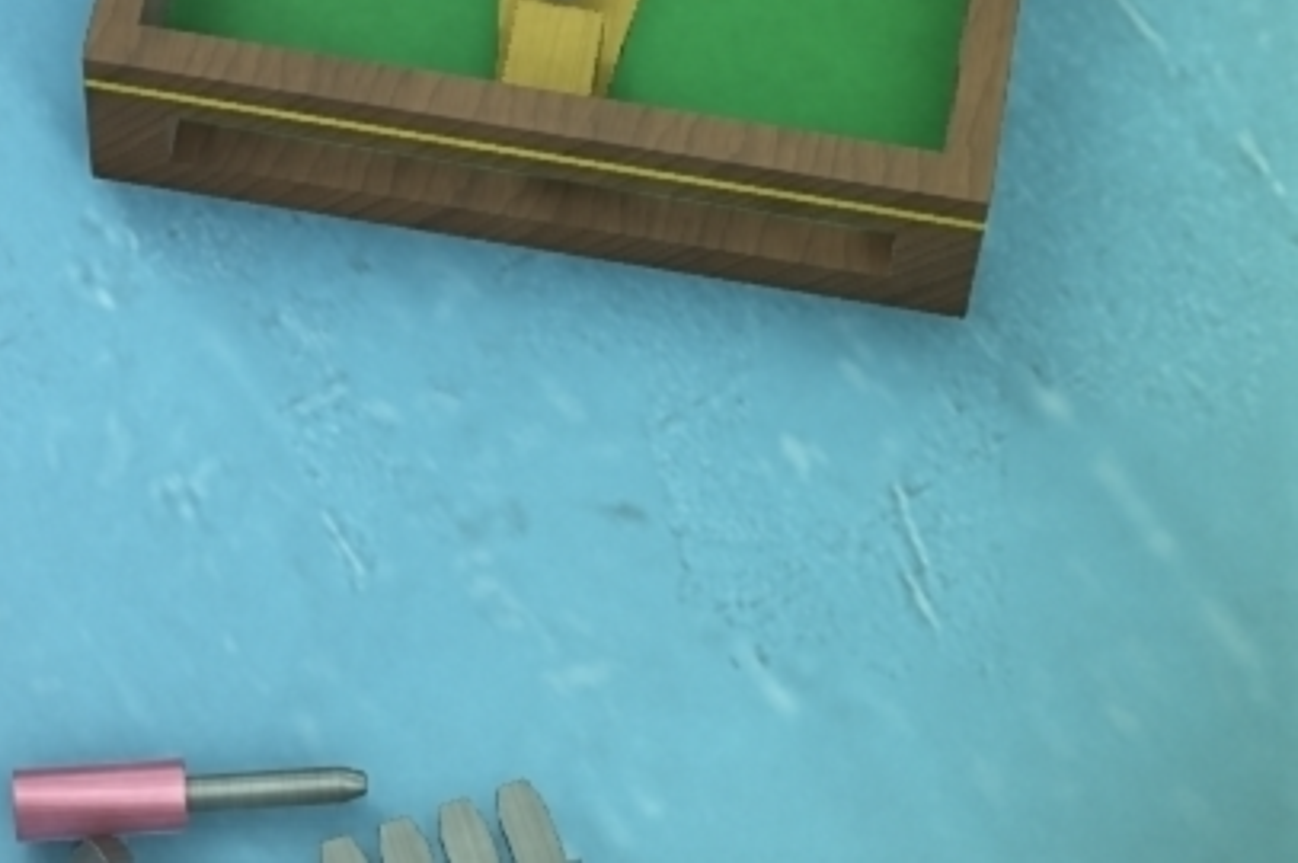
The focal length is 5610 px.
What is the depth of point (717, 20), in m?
0.96
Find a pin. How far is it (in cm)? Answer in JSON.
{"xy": [65, 810], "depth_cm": 89.2}
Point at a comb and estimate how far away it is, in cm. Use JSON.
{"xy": [519, 813], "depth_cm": 89.9}
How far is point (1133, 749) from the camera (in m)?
0.91
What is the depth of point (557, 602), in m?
0.92
